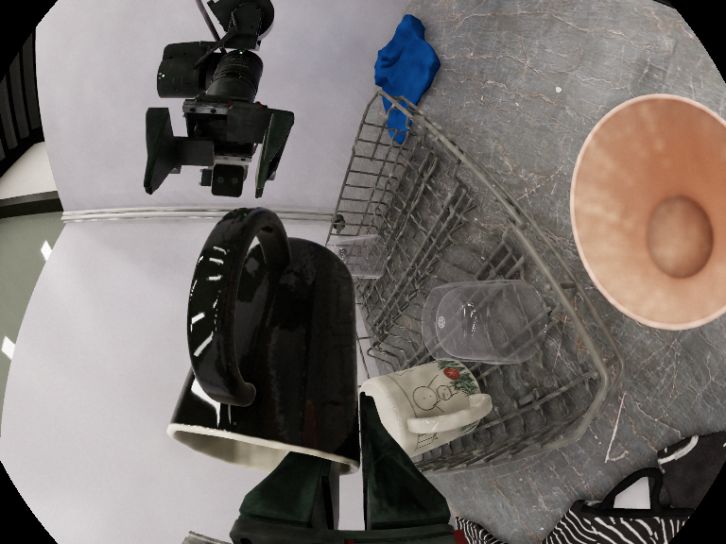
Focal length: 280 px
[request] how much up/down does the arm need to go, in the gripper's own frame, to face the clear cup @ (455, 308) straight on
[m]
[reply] up 0.045 m
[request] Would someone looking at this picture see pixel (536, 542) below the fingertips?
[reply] yes
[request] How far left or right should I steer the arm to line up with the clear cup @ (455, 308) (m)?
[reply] right 0.076 m
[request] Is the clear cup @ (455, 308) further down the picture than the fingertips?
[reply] no
